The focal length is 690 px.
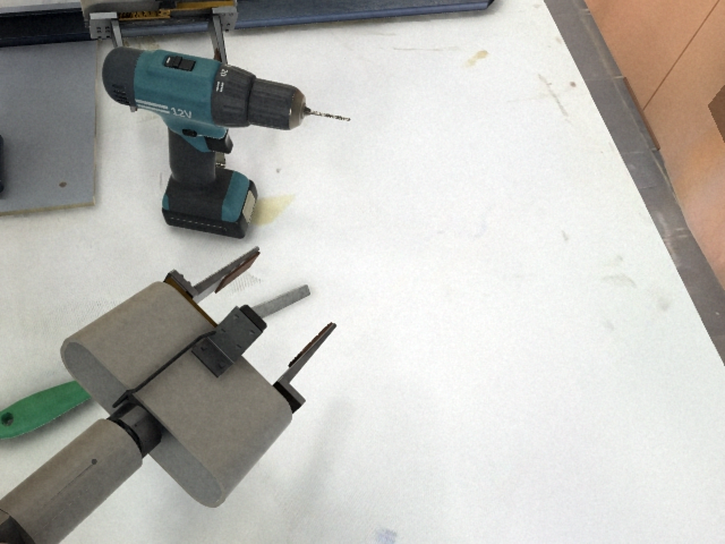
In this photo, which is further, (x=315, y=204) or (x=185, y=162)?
(x=315, y=204)

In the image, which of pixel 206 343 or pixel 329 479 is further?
pixel 329 479

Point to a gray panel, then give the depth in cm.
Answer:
[47,81], 82.6 cm

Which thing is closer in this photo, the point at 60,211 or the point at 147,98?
the point at 147,98

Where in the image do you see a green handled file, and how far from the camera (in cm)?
(30, 416), 58.9 cm

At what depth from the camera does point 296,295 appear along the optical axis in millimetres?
687

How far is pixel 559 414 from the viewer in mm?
641

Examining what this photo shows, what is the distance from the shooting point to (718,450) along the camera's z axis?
0.631 metres

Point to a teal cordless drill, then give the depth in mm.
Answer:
(186, 108), 574 mm

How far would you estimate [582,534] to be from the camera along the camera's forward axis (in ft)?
1.916

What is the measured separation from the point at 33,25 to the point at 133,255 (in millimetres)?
371

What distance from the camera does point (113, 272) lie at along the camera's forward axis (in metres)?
0.696

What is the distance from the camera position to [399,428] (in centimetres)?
62.5

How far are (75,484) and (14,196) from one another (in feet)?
1.431

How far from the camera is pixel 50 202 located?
2.395ft

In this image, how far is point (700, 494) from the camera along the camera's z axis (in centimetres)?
60.8

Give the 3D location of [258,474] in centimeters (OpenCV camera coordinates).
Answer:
(-9.0, 17.6, 59.6)

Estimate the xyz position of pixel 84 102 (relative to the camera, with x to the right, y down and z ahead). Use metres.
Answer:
(-0.329, -0.200, 0.810)

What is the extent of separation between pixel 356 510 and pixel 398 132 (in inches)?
17.50

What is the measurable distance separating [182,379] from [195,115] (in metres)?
0.232
